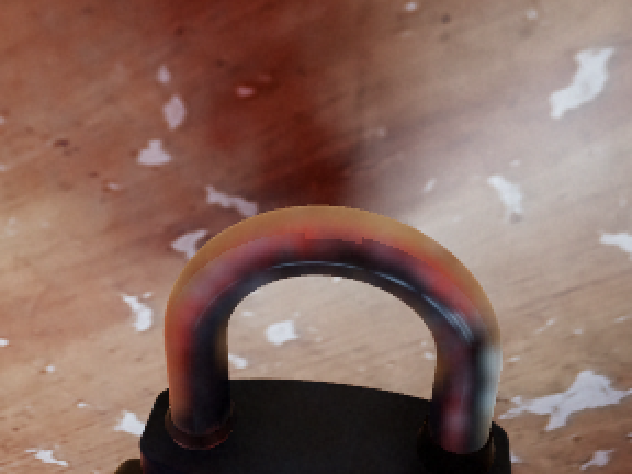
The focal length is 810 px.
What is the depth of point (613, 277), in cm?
12.7
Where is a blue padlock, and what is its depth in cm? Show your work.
Location: (246, 442)
Endpoints: (168, 388), (497, 388)
Size in pixels = 497 − 168 = 329 px
True size ≈ 3.1 cm
Distance = focal length × true size / size in pixels = 810 × 3.1 / 329 = 7.6 cm
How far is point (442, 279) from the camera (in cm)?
6.8
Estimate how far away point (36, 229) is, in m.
0.128
